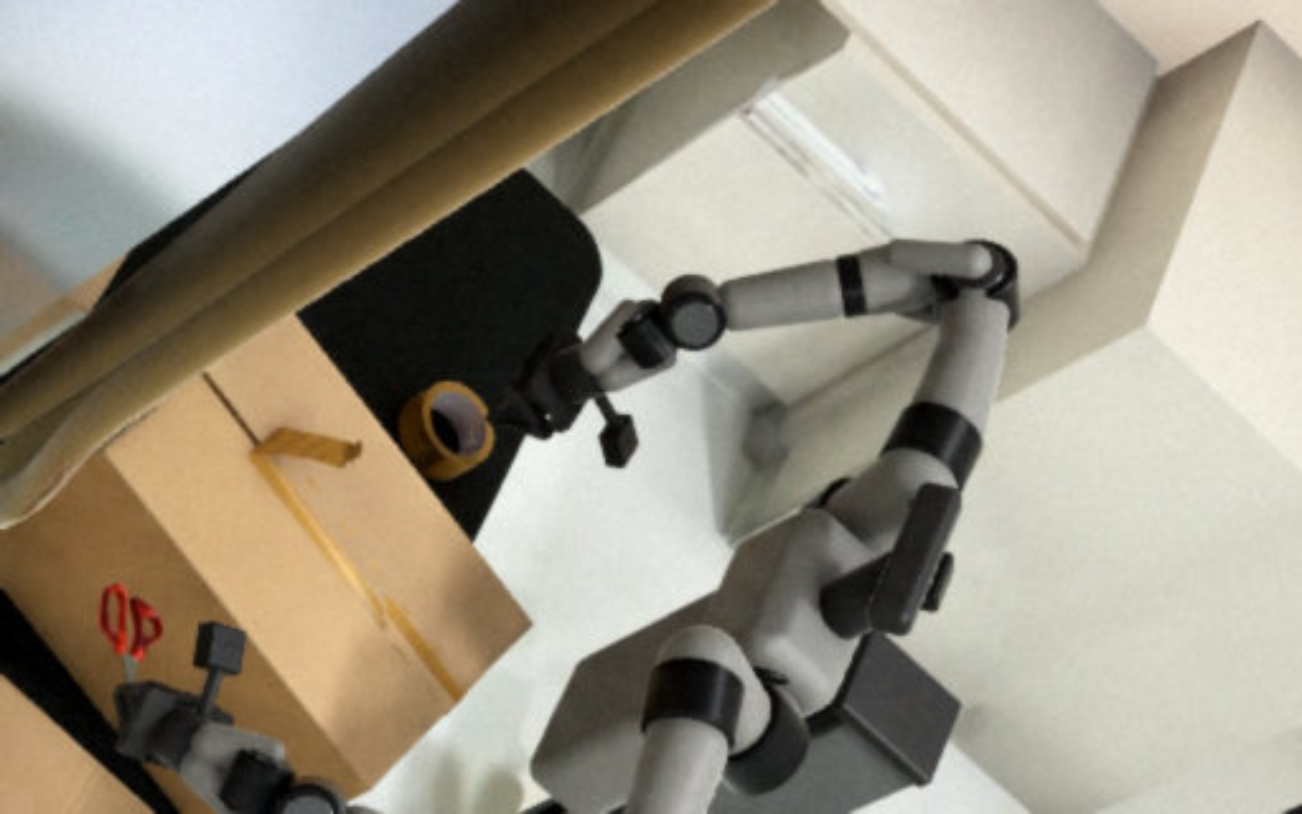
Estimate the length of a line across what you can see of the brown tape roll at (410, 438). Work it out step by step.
Actual span ≈ 9.3 cm
Edges: (422, 393), (467, 468)
Span in pixels = √((467 - 422)² + (468 - 393)²) = 87 px
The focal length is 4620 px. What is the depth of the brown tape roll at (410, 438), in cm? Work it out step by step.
Distance from the camera = focal length · actual span / span in pixels = 4620 · 9.3 / 87 = 493.9 cm
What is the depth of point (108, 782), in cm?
447.8
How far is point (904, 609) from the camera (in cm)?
426.3
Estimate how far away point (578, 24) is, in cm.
326.6
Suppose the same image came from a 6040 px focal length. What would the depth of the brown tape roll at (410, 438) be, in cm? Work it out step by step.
Distance from the camera = focal length · actual span / span in pixels = 6040 · 9.3 / 87 = 645.7 cm
